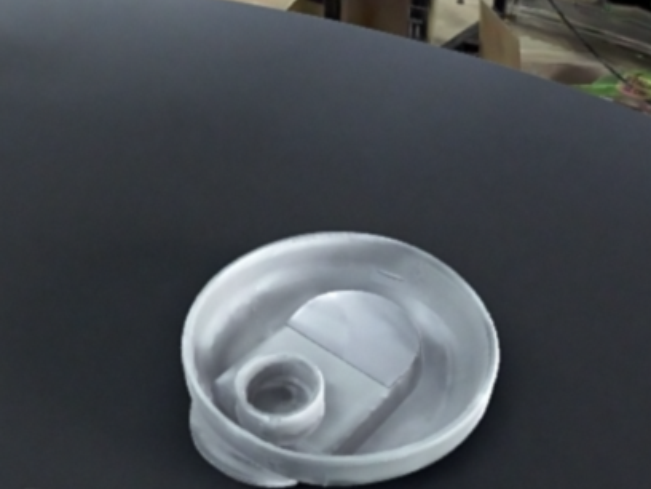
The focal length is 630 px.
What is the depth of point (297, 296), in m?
0.20
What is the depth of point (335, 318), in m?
0.19
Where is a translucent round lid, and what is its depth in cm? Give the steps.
Location: (284, 363)
Opposite edges: (183, 362), (497, 355)
Span in pixels = sqrt((497 - 183)**2 + (362 - 355)**2) = 314 px
Real span ~ 8.4 cm
Distance = focal length * real span / span in pixels = 630 * 8.4 / 314 = 16.9 cm
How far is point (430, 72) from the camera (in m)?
0.34
